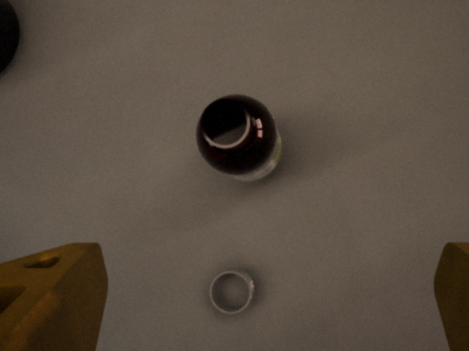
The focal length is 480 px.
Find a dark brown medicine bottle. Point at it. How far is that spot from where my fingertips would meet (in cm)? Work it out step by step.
Where the fingertips would meet: pixel (271, 262), depth ≈ 10.4 cm
Dark brown medicine bottle: pixel (247, 153), depth ≈ 26.4 cm
Ahead = object depth - fingertip depth = 26.4 - 10.4 = 16.0 cm
Right of the fingertips ≈ -0.4 cm
Down from the fingertips ≈ -3.2 cm
Straight-line distance = √(ahead² + right² + down²) = √(16.0² + (-0.4)² + (-3.2)²) = 16.3 cm
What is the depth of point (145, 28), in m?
0.373
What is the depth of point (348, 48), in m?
0.352
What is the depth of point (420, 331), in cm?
33.5
